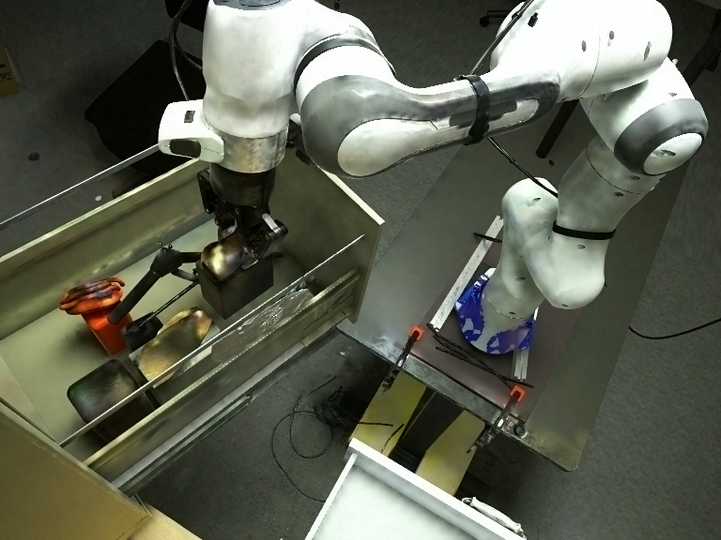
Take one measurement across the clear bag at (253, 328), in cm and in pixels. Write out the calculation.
Physical size ≈ 15.6 cm
Edges: (212, 358), (308, 290)
Apparent size = √((308 − 212)² + (358 − 290)²) = 118 px
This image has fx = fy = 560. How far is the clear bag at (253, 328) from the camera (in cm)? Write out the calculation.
Depth = focal length × physical size ÷ apparent size = 560 × 15.6 ÷ 118 = 74.0 cm
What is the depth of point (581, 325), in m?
1.339
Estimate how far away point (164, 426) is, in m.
0.749
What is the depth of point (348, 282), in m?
0.848
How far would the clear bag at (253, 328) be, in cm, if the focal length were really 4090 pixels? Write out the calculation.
Depth = focal length × physical size ÷ apparent size = 4090 × 15.6 ÷ 118 = 540.7 cm
